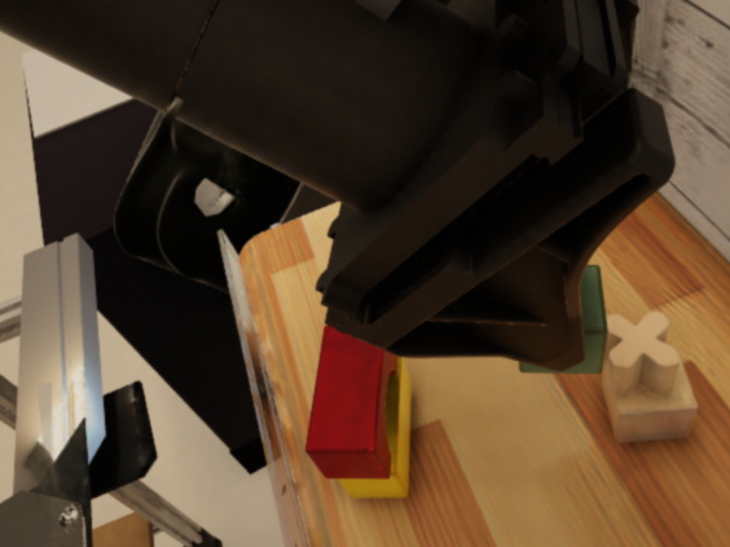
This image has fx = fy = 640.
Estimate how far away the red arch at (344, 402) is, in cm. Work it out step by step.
Real size: about 3.1 cm
Edge pixels: (312, 401), (385, 405)
Size in pixels = sqrt((385 - 312)^2 + (405 - 401)^2) = 73 px
Depth = focal length * real size / size in pixels = 640 * 3.1 / 73 = 27.2 cm
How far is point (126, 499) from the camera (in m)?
0.67
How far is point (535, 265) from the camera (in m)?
0.18
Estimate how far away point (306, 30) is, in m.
0.13
